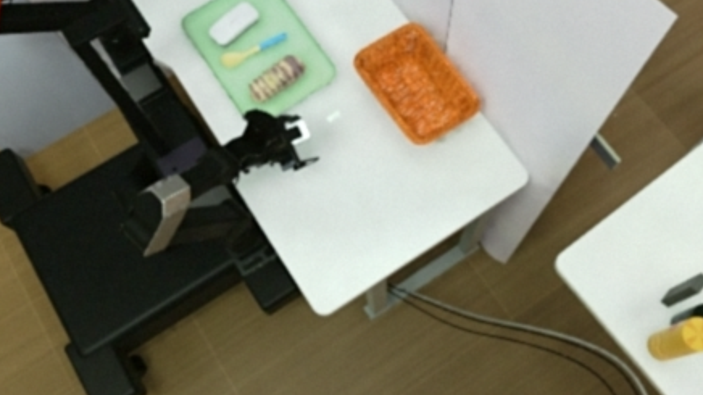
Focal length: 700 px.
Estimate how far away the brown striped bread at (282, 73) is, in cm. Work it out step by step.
Actual size ≈ 15.6 cm
Edges: (250, 94), (303, 61)
Size in the image = √((303 - 250)² + (94 - 61)²) = 62 px
Depth = focal length · actual size / size in the image = 700 · 15.6 / 62 = 176.1 cm
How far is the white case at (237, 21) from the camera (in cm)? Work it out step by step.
Actual size ≈ 13.0 cm
Edges: (215, 40), (253, 8)
Size in the image = √((253 - 215)² + (40 - 8)²) = 50 px
Depth = focal length · actual size / size in the image = 700 · 13.0 / 50 = 182.0 cm
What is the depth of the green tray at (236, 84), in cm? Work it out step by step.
Actual size ≈ 26.7 cm
Edges: (215, 77), (300, 19)
Size in the image = √((300 - 215)² + (77 - 19)²) = 103 px
Depth = focal length · actual size / size in the image = 700 · 26.7 / 103 = 181.5 cm
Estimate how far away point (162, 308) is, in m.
2.060
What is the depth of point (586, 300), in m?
1.571
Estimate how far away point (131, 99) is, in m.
1.561
